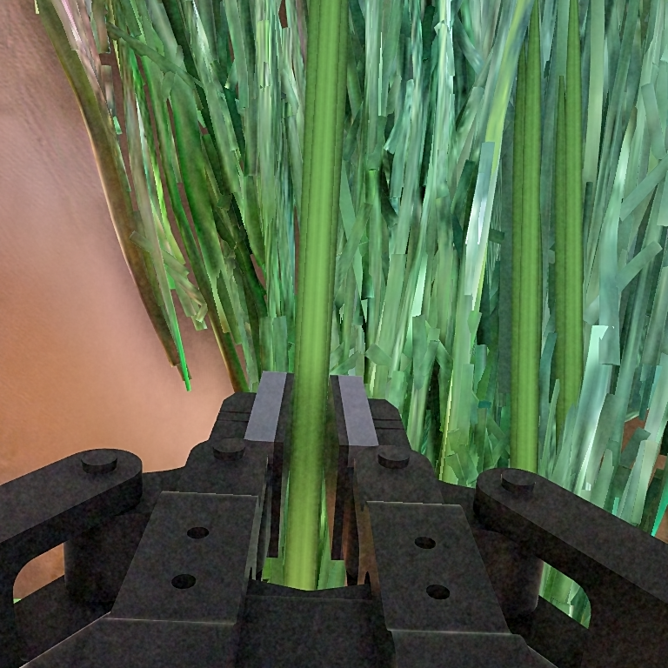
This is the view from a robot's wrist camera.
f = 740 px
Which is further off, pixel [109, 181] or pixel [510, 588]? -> Pixel [109, 181] is farther.
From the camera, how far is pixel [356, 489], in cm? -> It's roughly 11.0 centimeters from the lens.
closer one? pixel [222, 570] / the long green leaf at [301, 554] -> That would be pixel [222, 570].
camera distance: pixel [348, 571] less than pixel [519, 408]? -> yes
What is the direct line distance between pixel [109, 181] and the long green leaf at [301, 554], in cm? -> The distance is about 14.7 centimeters.
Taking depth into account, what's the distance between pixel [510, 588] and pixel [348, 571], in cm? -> approx 2.6 centimeters
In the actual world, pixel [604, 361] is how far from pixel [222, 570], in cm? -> Roughly 15.2 centimeters in a straight line.
